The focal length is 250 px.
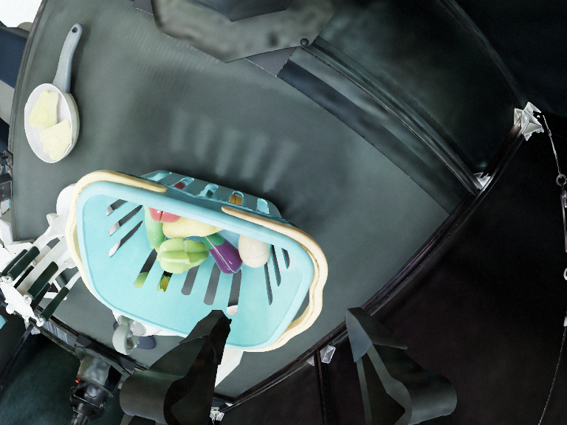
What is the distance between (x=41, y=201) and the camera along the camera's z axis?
316mm

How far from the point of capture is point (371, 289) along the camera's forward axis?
415mm

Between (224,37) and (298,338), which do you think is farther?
(298,338)

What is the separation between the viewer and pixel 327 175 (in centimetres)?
31.4

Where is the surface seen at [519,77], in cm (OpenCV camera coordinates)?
(33.9, -19.4, 21.4)

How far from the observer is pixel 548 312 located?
15.4cm

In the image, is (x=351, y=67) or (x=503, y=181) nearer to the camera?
(x=351, y=67)

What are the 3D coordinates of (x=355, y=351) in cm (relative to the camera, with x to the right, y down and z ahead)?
(3.8, 7.3, 11.5)

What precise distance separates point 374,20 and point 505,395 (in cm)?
45.4

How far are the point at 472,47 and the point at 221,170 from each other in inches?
15.15

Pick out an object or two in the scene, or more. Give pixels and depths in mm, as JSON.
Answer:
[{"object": "green vegetable", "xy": [173, 259], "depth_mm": 291}]

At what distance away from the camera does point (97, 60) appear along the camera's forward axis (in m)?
0.23

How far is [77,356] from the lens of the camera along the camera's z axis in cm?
50.9

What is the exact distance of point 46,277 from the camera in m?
0.20

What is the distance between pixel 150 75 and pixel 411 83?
317 millimetres

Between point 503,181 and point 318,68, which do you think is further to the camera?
point 503,181

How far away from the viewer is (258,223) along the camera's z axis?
198mm

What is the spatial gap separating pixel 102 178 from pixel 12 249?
48.7 cm
